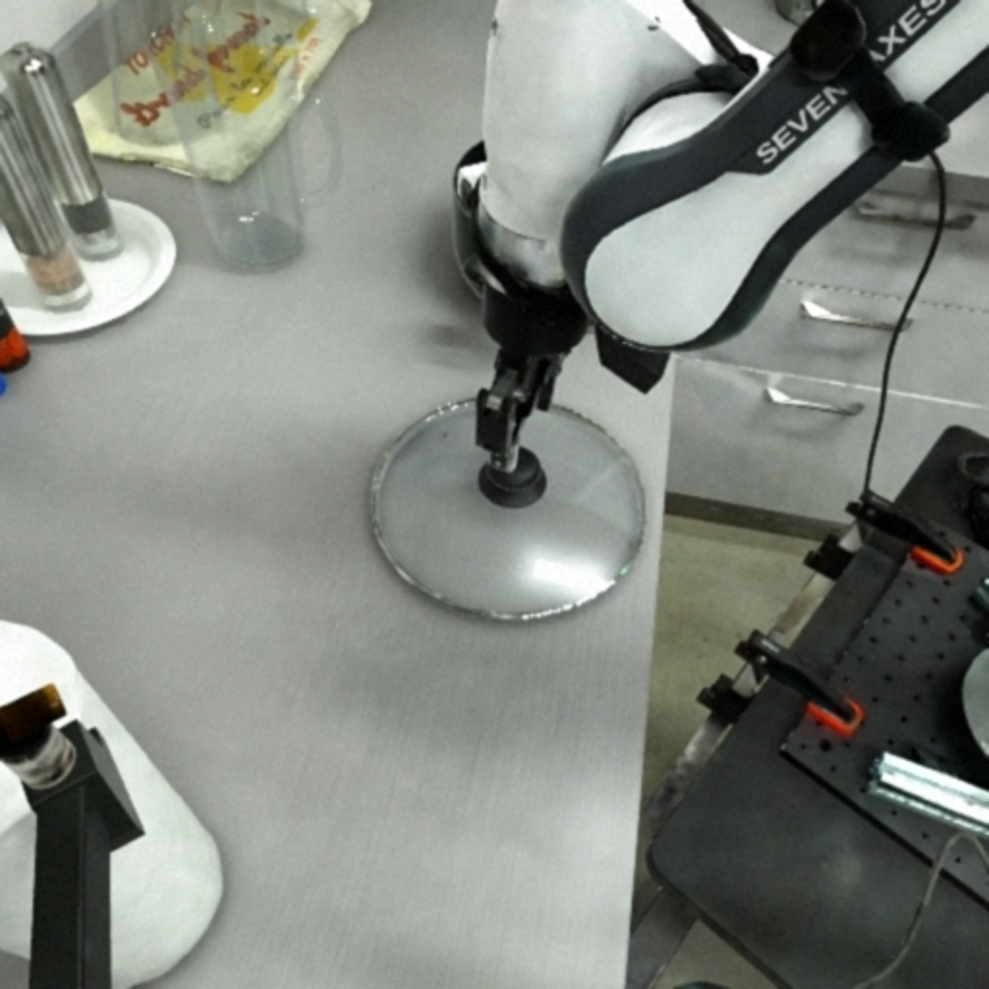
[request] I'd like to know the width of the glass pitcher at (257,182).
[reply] 15.4 cm
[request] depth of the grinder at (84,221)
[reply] 87.6 cm
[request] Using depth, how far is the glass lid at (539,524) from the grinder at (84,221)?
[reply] 59.3 cm
